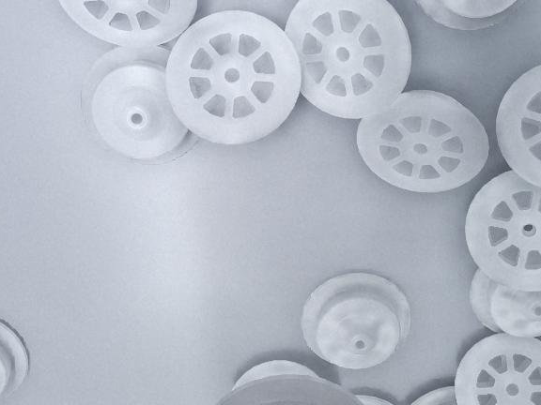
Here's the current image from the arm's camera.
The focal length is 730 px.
I want to know how far the loose wheel at column 362, row 333 is from pixel column 139, row 249.
Approx. 5.8 cm
Can you tell how far pixel column 344, row 45 is from the camera?
Approx. 14.7 cm
What's the range from the camera to pixel column 82, row 270?
Approx. 18.2 cm
Looking at this photo, what's the depth of pixel column 484, row 52?
Approx. 15.9 cm
